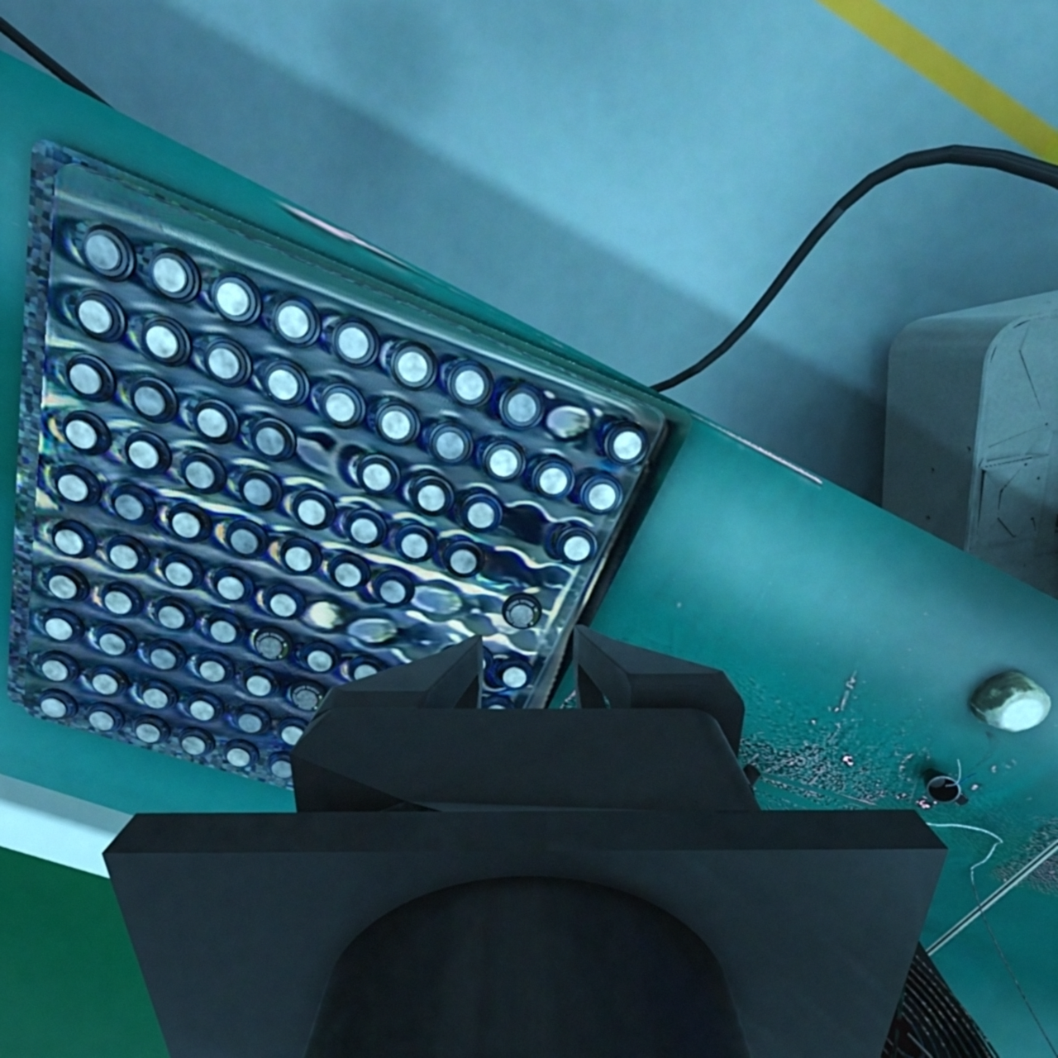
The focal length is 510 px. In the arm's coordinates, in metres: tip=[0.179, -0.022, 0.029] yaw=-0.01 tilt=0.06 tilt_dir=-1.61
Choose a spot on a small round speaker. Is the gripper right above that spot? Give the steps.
Small round speaker: at (525, 615)
Spot straight below the gripper: (528, 597)
Offset right in the image ≈ -0.001 m
Offset up in the image ≈ -0.007 m
Image right, in the arm's axes = (cos(yaw), sin(yaw)) = (cos(-0.01), sin(-0.01)) = (1.000, -0.010)
Image up, in the arm's axes = (-sin(yaw), cos(yaw)) = (0.010, 1.000)
Move = offset right × image right + offset up × image up = -0.001 × (1.000, -0.010) + (-0.007) × (0.010, 1.000) = (-0.001, -0.007) m
Target = tip + move = (0.179, -0.022) + (-0.001, -0.007) = (0.178, -0.029) m
Distance to move = √((-0.001)² + (-0.007)²) = 0.007 m
Lined up (within 0.02 m)? 0.007 < 0.02, so yes
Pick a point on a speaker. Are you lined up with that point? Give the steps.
Speaker: at (100, 382)
Spot straight below the gripper: (528, 597)
Offset right in the image ≈ -0.142 m
Offset up in the image ≈ 0.082 m
Image right, in the arm's axes = (cos(yaw), sin(yaw)) = (cos(-0.01), sin(-0.01)) = (1.000, -0.010)
Image up, in the arm's axes = (-sin(yaw), cos(yaw)) = (0.010, 1.000)
Move = offset right × image right + offset up × image up = -0.142 × (1.000, -0.010) + 0.082 × (0.010, 1.000) = (-0.141, 0.083) m
Target = tip + move = (0.179, -0.022) + (-0.141, 0.083) = (0.038, 0.061) m
Distance to move = √((-0.141)² + 0.083²) = 0.164 m
Lined up (within 0.02 m)? 0.164 ≥ 0.02, so no
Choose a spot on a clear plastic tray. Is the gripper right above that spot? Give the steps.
Clear plastic tray: at (73, 183)
Spot straight below the gripper: (528, 597)
Offset right in the image ≈ -0.135 m
Offset up in the image ≈ 0.139 m
Image right, in the arm's axes = (cos(yaw), sin(yaw)) = (cos(-0.01), sin(-0.01)) = (1.000, -0.010)
Image up, in the arm's axes = (-sin(yaw), cos(yaw)) = (0.010, 1.000)
Move = offset right × image right + offset up × image up = -0.135 × (1.000, -0.010) + 0.139 × (0.010, 1.000) = (-0.134, 0.140) m
Target = tip + move = (0.179, -0.022) + (-0.134, 0.140) = (0.045, 0.118) m
Distance to move = √((-0.134)² + 0.140²) = 0.194 m
Lined up (within 0.02 m)? 0.194 ≥ 0.02, so no
